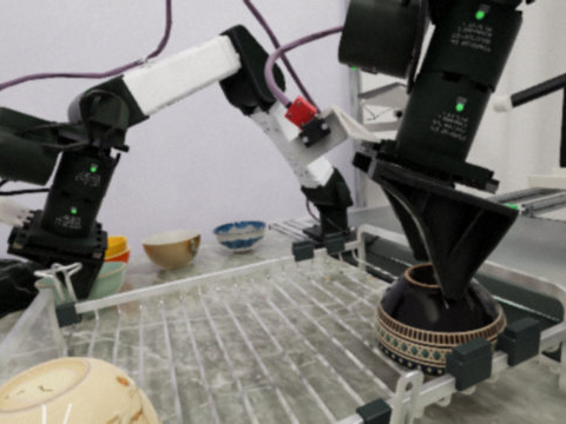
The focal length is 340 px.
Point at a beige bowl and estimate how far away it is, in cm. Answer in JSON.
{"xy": [179, 252], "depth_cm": 66.8}
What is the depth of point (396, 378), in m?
0.327
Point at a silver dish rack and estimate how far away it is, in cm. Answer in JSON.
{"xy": [522, 348], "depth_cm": 24.2}
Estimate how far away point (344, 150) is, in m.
1.120
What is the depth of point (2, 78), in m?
0.706
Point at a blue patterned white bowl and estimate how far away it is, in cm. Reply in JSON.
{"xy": [239, 236], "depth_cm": 71.4}
